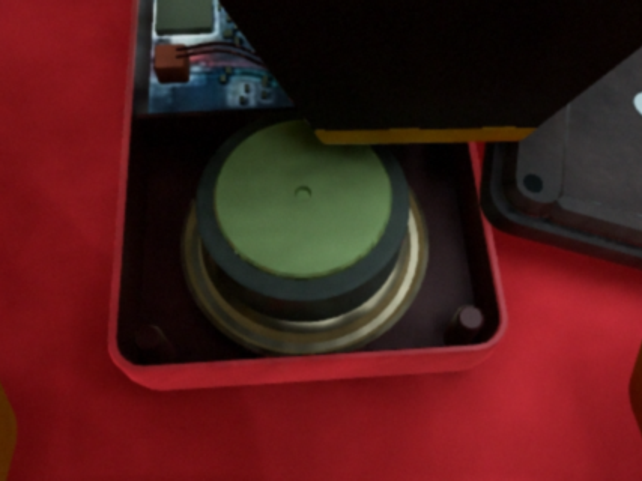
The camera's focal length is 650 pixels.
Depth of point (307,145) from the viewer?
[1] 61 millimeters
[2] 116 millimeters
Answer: 2
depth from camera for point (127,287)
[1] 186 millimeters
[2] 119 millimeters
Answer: 2
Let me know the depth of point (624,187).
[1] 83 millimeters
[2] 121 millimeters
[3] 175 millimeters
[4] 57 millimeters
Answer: 2
